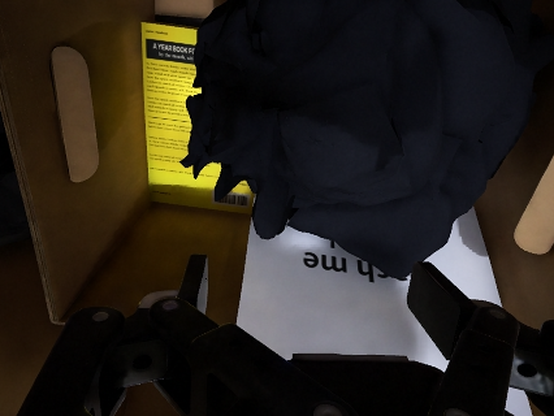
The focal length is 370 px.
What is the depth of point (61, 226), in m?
0.294
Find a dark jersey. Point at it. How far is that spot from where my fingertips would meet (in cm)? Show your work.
Where the fingertips would meet: pixel (303, 263), depth ≈ 17.2 cm
Dark jersey: pixel (312, 85), depth ≈ 22.4 cm
Forward = object depth − fingertip depth = 22.4 − 17.2 = 5.2 cm
Right of the fingertips ≈ 1.2 cm
Down from the fingertips ≈ -10.0 cm
Distance = √(forward² + right² + down²) = √(5.2² + 1.2² + (-10.0)²) = 11.3 cm
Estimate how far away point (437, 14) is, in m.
0.229
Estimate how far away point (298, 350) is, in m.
0.293
